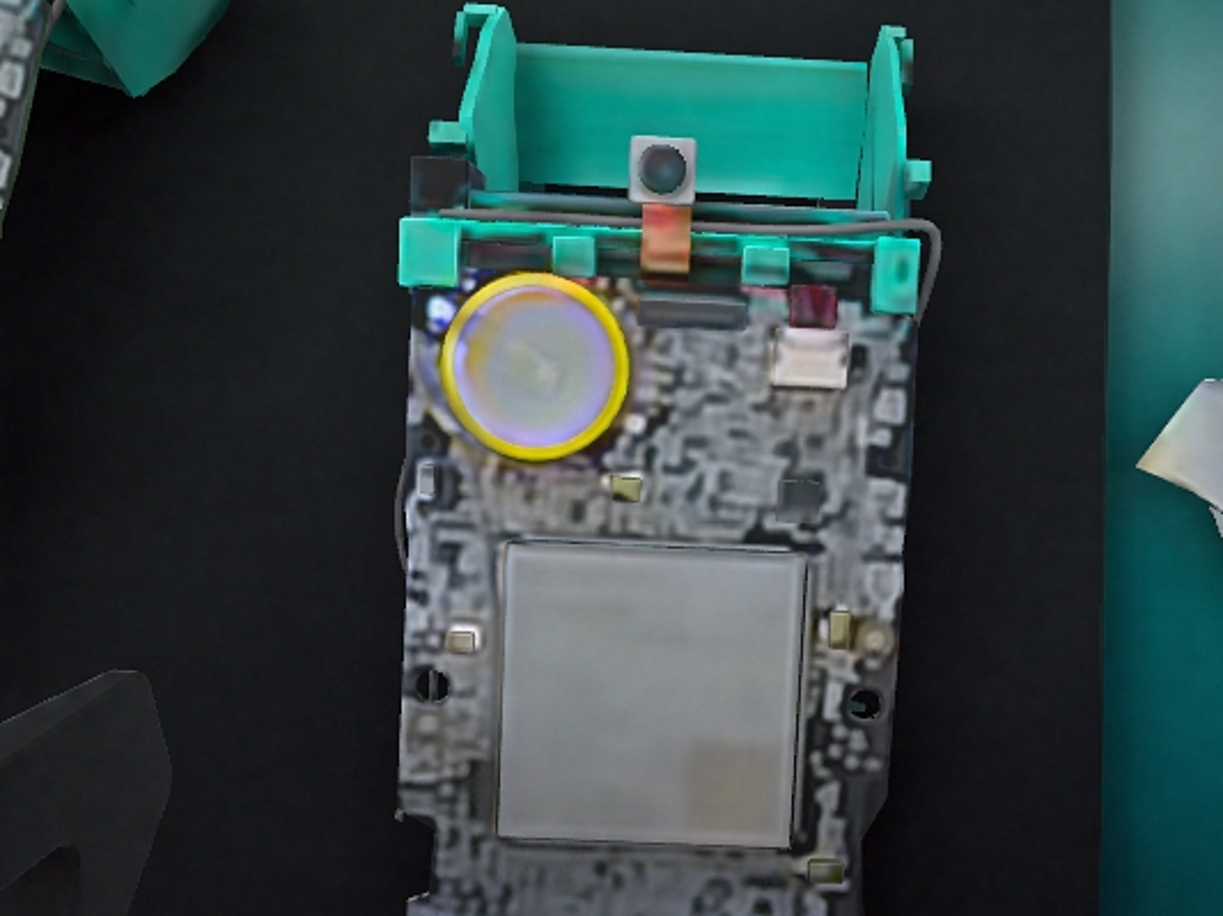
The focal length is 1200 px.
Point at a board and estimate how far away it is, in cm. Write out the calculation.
Position in the image: (583, 464)
Edges: (406, 461), (910, 463)
Size in pixels = sqrt((910 - 406)**2 + (463 - 461)**2) = 504 px
True size ~ 6.8 cm
Depth = focal length * true size / size in pixels = 1200 * 6.8 / 504 = 16.2 cm
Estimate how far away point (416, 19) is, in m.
0.218
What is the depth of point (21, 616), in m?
0.190
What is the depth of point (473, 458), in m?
0.161
